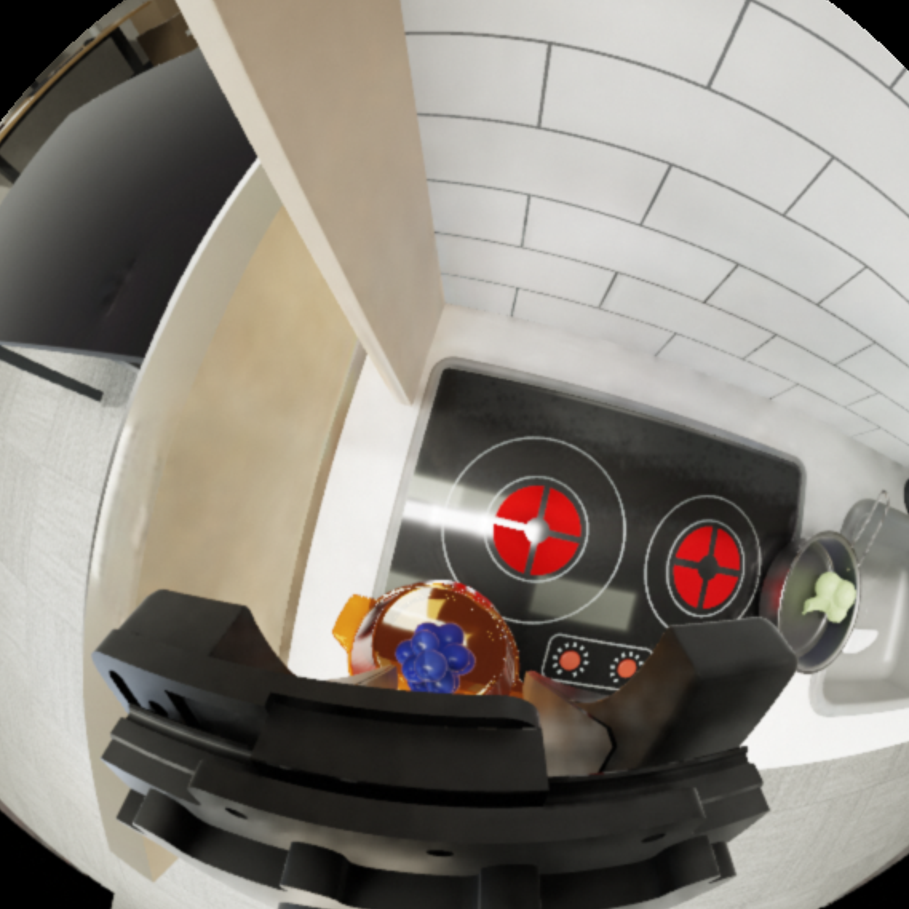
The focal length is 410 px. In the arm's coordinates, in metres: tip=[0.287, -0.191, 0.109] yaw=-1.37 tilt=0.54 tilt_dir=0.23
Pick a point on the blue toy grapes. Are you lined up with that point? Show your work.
Blue toy grapes: pixel (428, 650)
Where the gripper would land: (466, 635)
Error right in the image ≈ -0.018 m
Error up in the image ≈ -0.003 m
Image right, in the arm's axes = (cos(yaw), sin(yaw)) = (cos(-1.37), sin(-1.37)) = (0.199, -0.980)
Image up, in the arm's axes = (-sin(yaw), cos(yaw)) = (0.980, 0.199)
Move = error right * image right + error up * image up = -0.018 * (0.199, -0.980) + (-0.003) * (0.980, 0.199) = (-0.007, 0.017) m
Goal = tip + move = (0.287, -0.191) + (-0.007, 0.017) = (0.280, -0.174) m
Distance to move = sqrt((-0.007)^2 + 0.017^2) = 0.018 m
Lined up (within 0.02 m)? 0.018 < 0.02, so yes
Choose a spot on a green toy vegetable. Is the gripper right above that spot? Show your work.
Green toy vegetable: pixel (837, 606)
Where the gripper would land: (466, 635)
Error right in the image ≈ 0.257 m
Error up in the image ≈ 0.007 m
Image right, in the arm's axes = (cos(yaw), sin(yaw)) = (cos(-1.37), sin(-1.37)) = (0.199, -0.980)
Image up, in the arm's axes = (-sin(yaw), cos(yaw)) = (0.980, 0.199)
Move = error right * image right + error up * image up = 0.257 * (0.199, -0.980) + 0.007 * (0.980, 0.199) = (0.058, -0.250) m
Goal = tip + move = (0.287, -0.191) + (0.058, -0.250) = (0.345, -0.441) m
Distance to move = sqrt(0.058^2 + (-0.250)^2) = 0.257 m
Lined up (within 0.02 m)? 0.257 >= 0.02, so no
